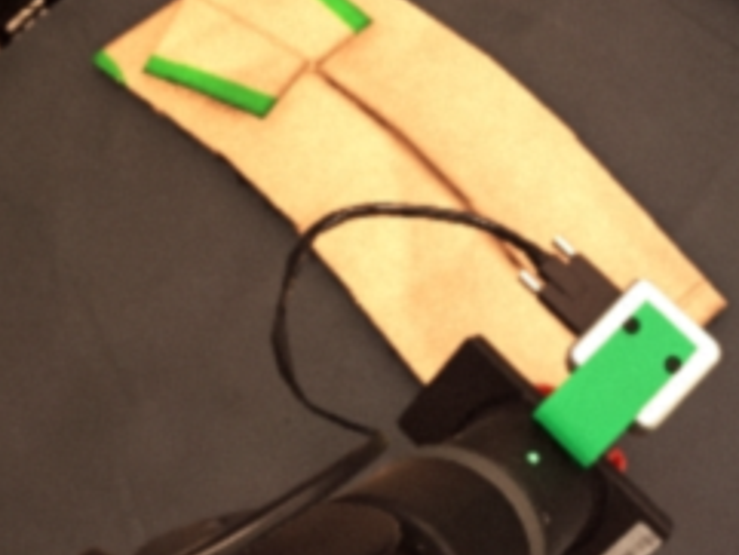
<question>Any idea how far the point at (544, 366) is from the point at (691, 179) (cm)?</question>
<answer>15</answer>
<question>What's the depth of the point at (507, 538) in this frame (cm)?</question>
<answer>21</answer>
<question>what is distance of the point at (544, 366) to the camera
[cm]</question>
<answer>42</answer>
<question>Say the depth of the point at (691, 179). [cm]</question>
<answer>46</answer>
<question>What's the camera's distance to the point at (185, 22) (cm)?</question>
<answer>52</answer>
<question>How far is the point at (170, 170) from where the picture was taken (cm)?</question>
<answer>49</answer>
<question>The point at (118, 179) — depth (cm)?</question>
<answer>49</answer>
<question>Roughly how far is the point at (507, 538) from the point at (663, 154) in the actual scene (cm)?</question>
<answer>33</answer>
